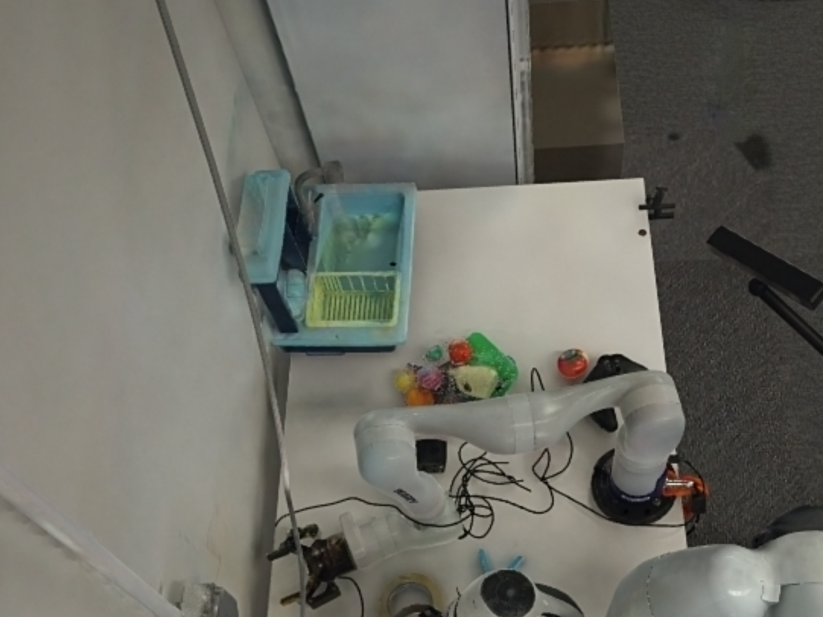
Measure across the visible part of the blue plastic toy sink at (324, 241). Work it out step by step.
Real span ≈ 38.8 cm
Edge pixels: (317, 355), (329, 161)
Span in the image = √((329 − 317)² + (355 − 161)²) = 194 px
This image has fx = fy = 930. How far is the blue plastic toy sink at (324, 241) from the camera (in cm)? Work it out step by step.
Distance from the camera = focal length × real span ÷ span in the image = 930 × 38.8 ÷ 194 = 186.0 cm
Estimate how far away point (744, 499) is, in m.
2.493
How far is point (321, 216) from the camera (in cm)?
194.2
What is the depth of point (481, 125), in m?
1.991
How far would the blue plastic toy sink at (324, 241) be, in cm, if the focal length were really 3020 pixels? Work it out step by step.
Distance from the camera = focal length × real span ÷ span in the image = 3020 × 38.8 ÷ 194 = 604.0 cm
